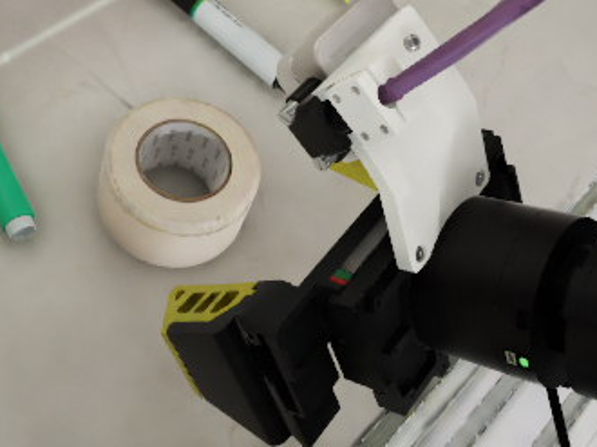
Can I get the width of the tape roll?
67 millimetres
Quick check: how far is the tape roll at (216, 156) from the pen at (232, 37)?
82 millimetres
